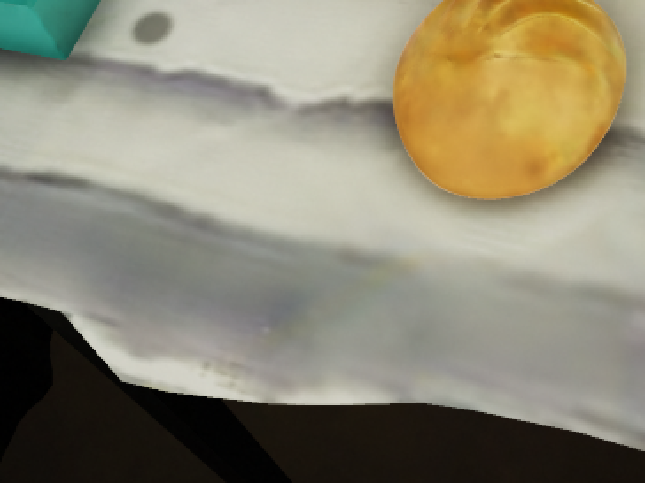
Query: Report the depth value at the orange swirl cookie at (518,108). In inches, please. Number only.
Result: 5.7
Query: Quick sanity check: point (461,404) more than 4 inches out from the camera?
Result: Yes
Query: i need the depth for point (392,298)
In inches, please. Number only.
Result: 5.7
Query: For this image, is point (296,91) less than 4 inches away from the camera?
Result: No
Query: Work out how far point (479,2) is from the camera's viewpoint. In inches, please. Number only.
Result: 6.0
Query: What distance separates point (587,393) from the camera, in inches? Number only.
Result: 5.2
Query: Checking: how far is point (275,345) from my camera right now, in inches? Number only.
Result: 5.7
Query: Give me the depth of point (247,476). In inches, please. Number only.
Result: 26.9
